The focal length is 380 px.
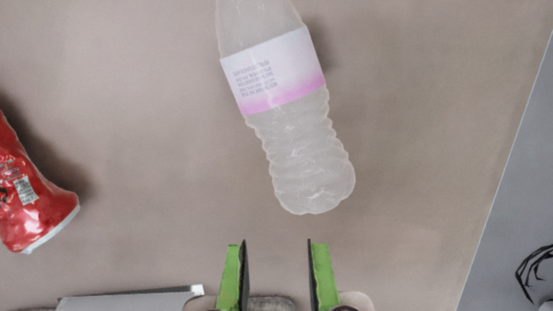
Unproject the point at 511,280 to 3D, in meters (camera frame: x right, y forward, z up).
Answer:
(0.855, 1.394, -0.455)

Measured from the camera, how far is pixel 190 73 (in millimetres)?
267

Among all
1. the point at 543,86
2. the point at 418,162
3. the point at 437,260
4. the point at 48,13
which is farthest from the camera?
the point at 543,86

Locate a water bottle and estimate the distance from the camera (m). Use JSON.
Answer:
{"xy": [289, 92], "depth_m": 0.215}

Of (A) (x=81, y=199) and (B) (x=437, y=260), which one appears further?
(B) (x=437, y=260)

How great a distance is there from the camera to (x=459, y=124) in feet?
0.92

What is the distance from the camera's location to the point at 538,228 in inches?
51.79

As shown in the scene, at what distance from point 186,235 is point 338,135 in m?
0.15

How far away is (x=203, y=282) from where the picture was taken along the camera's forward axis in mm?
332

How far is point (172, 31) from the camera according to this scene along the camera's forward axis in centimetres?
25.7

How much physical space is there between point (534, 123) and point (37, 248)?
132.6 cm

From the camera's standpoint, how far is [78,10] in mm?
252

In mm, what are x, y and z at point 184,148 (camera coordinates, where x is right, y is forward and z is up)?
(-69, 287, 5)

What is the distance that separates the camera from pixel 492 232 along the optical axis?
132.0 cm

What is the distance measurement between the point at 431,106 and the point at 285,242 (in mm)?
156

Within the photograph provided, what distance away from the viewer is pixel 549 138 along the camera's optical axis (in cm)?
119.8

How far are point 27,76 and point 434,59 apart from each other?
28.3 cm

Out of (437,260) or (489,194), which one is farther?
(437,260)
